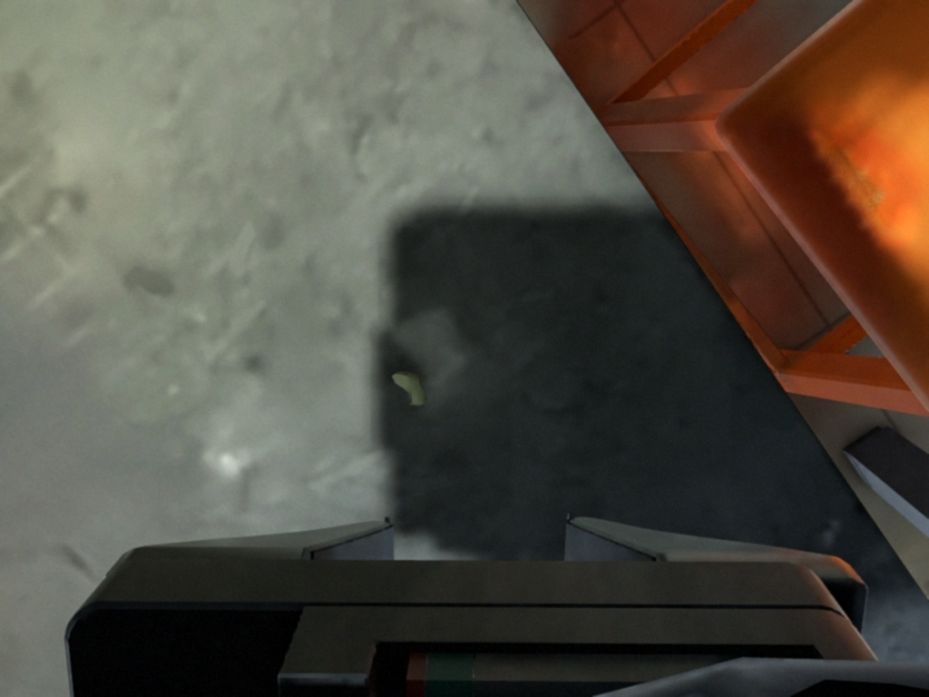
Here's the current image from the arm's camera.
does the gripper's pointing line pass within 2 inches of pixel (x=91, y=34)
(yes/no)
no
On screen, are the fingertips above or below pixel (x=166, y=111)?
The fingertips appear below pixel (x=166, y=111) in the 2D image.
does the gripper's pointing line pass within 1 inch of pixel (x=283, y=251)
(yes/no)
no
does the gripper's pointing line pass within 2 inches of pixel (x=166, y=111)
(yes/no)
no
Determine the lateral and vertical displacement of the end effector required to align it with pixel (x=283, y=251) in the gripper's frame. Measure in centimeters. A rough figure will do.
It's 4 centimeters left and 5 centimeters up.
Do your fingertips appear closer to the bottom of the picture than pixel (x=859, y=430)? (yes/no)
Yes.
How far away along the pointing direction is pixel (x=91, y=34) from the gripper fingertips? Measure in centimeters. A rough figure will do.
4 centimeters forward.
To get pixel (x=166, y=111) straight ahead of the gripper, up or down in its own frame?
It's up in the gripper's frame.
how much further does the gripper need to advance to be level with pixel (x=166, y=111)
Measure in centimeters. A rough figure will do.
About 4 centimeters.
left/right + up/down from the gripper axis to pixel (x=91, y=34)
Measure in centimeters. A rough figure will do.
It's 7 centimeters left and 9 centimeters up in the gripper's frame.
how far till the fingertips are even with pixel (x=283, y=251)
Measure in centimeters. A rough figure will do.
I'd say 4 centimeters.
